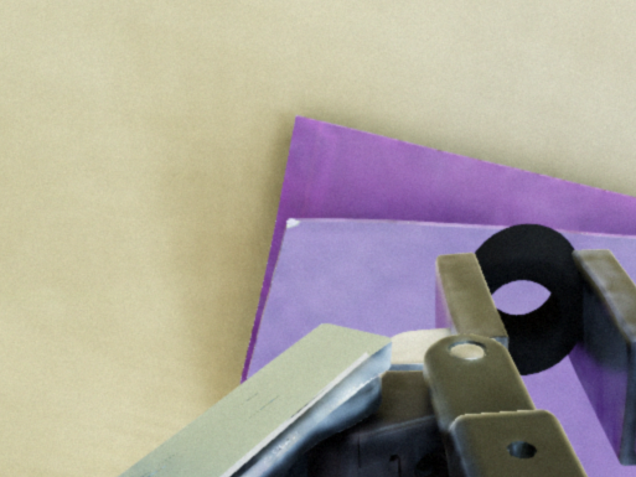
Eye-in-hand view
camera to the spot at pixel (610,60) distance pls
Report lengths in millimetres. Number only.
257
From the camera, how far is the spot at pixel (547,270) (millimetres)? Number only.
159
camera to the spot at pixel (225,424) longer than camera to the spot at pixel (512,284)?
No
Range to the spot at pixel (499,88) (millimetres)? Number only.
263
